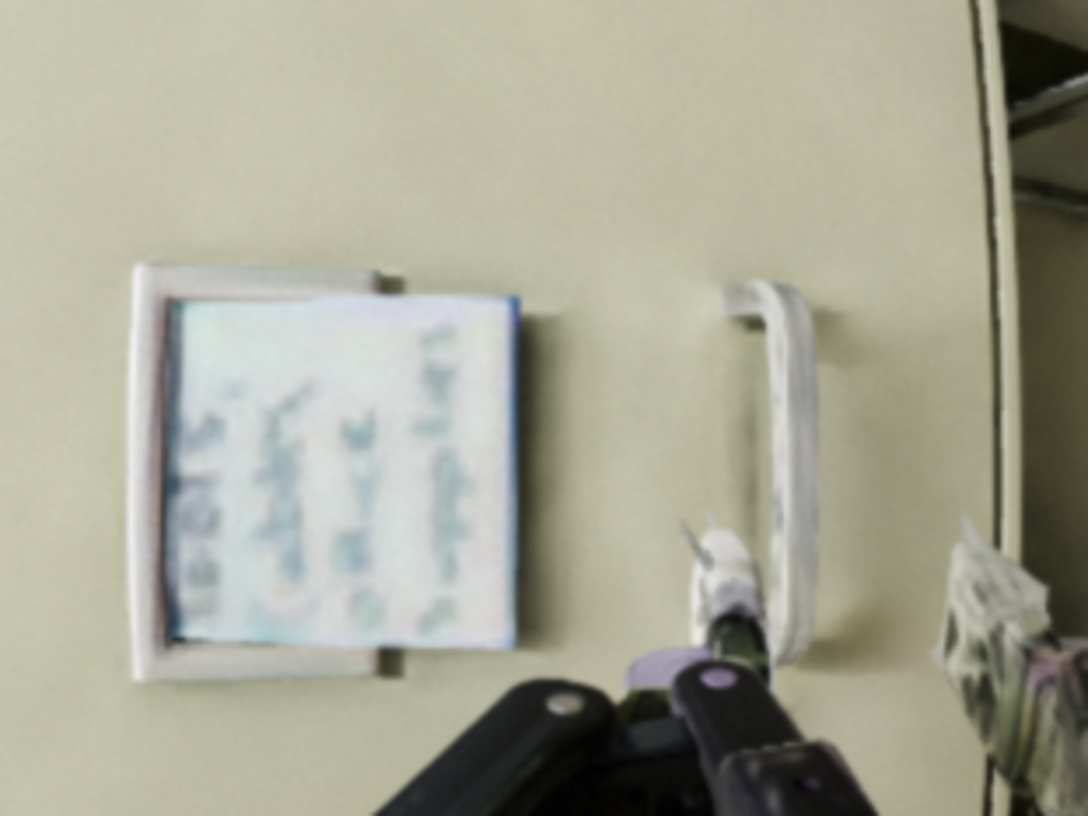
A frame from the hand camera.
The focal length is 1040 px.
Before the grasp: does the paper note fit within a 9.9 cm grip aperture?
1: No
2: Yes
2
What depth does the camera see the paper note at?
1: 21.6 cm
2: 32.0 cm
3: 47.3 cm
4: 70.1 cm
1
